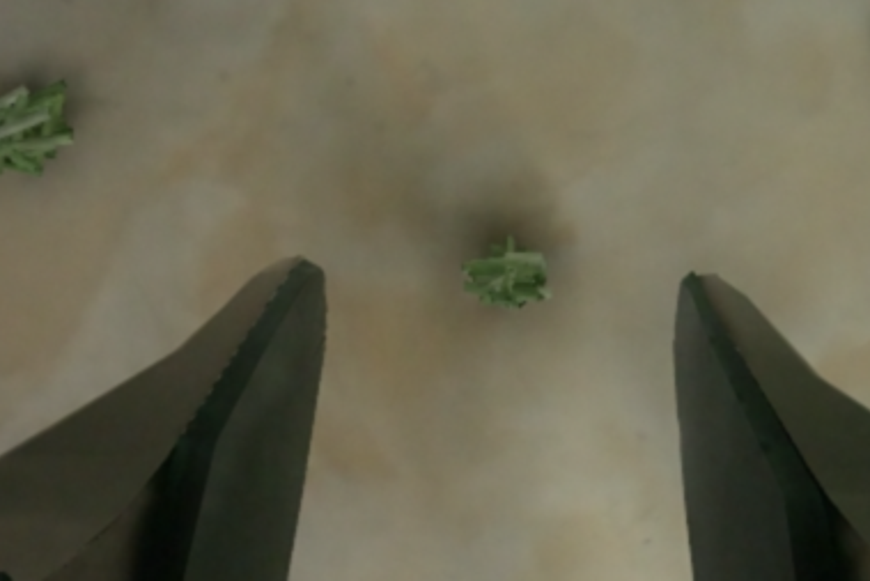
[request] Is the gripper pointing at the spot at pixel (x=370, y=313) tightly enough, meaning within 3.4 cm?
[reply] no
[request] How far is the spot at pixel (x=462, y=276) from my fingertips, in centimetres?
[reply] The spot at pixel (x=462, y=276) sits 4.5 cm from the gripper's fingertips.
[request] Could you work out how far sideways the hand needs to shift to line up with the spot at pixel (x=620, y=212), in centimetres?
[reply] The lateral move that lines the hand up with the spot at pixel (x=620, y=212) is 1.7 cm to the right.
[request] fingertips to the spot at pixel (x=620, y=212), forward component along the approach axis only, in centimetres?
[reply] The approach depth from the fingertips to the spot at pixel (x=620, y=212) is about 2.7 cm.
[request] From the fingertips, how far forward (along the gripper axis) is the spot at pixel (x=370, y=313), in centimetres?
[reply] To be level with the spot at pixel (x=370, y=313), the gripper must still advance 1.7 cm.
